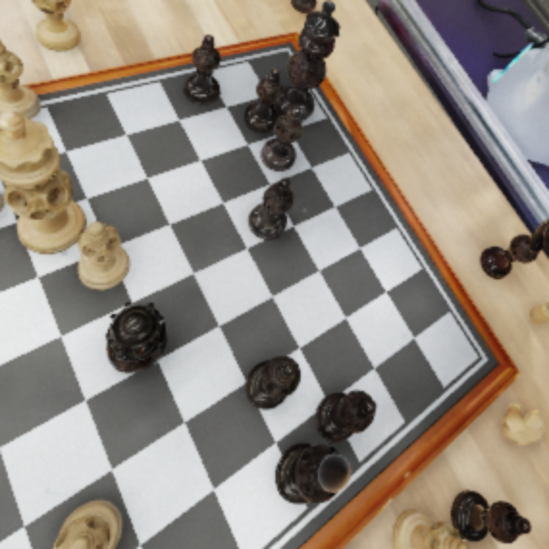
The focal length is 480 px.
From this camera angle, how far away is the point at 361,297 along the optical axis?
1.221 feet

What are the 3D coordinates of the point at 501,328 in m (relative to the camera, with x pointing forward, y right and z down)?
(0.408, 0.200, 0.046)

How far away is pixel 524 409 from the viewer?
0.39 m

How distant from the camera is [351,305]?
1.212 ft

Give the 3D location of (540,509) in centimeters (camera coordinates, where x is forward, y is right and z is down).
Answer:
(37.3, 20.0, 16.8)

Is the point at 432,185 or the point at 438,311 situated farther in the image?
the point at 432,185

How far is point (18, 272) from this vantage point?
339 millimetres

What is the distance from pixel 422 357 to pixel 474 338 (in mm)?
50

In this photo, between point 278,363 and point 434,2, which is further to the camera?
point 434,2

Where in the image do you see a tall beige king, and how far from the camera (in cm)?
(27, 166), 25.8 cm

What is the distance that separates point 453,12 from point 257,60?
442mm

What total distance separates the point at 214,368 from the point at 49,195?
142 mm

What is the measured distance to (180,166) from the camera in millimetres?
376

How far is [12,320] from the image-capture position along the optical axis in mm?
332

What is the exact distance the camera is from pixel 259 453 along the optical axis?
0.33m

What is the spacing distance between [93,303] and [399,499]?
237 millimetres

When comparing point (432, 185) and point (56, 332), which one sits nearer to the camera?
point (56, 332)

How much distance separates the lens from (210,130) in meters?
0.39
